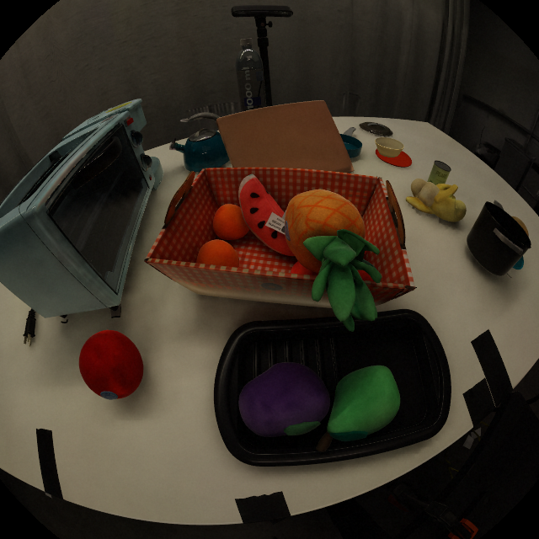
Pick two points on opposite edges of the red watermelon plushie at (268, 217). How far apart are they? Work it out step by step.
Actual span ≈ 5.0 cm
Edges: (251, 230), (280, 208)
Span in the image = sqrt((280 - 251)^2 + (230 - 208)^2) = 36 px
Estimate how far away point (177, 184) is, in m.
0.49
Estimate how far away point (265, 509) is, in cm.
15.0
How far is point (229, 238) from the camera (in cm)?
33.4
